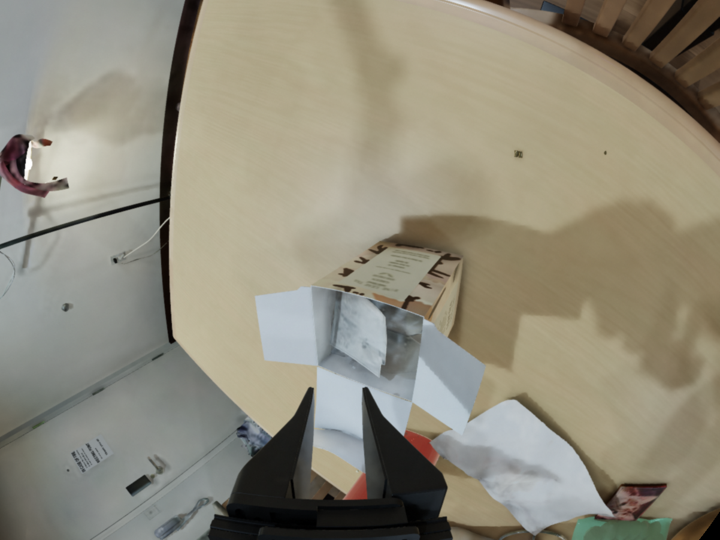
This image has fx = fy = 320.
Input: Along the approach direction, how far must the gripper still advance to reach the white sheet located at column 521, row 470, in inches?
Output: Approximately 3.4 inches.
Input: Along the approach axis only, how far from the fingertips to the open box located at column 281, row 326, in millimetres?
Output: About 67 millimetres.
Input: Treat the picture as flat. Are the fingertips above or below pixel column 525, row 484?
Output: In the picture, the fingertips are above pixel column 525, row 484.
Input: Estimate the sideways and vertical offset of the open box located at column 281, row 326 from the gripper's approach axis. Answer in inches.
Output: The gripper should go 1.6 inches left and 0.6 inches up.
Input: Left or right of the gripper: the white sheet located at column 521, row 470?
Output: Right, that's it.
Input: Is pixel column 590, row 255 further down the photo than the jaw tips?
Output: No.
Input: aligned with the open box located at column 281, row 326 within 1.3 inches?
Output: No.
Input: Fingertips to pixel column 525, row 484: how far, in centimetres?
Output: 34.1 centimetres, roughly.
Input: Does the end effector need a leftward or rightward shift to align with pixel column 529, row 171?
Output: Right for pixel column 529, row 171.
